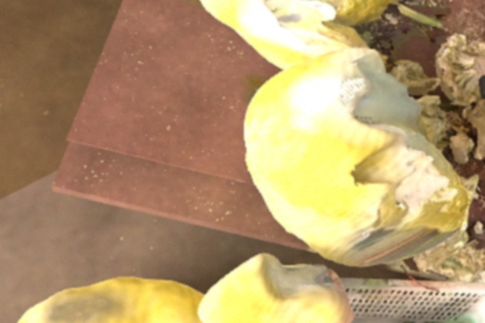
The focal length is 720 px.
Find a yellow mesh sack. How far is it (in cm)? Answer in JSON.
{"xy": [347, 177], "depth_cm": 152.5}
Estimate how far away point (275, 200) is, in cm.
169.7
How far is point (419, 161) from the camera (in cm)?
158.9
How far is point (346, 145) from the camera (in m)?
1.520
